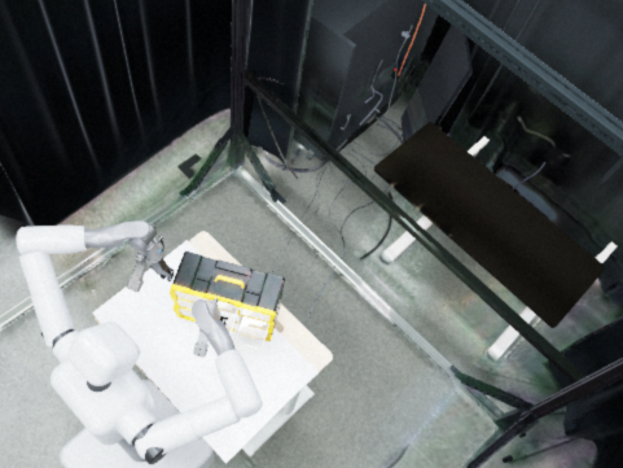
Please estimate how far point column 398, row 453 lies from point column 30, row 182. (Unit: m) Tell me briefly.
Estimated: 2.28m.

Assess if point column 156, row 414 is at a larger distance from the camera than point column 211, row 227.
No

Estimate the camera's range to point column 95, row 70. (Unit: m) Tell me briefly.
I'd estimate 2.93m.

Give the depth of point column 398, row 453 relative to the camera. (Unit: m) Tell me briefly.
I'd say 3.16m.

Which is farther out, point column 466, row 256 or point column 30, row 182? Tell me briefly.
Farther: point column 466, row 256

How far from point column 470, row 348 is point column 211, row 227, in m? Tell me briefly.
1.59m or so.

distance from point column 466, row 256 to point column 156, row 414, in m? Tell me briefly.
It comes to 1.96m.

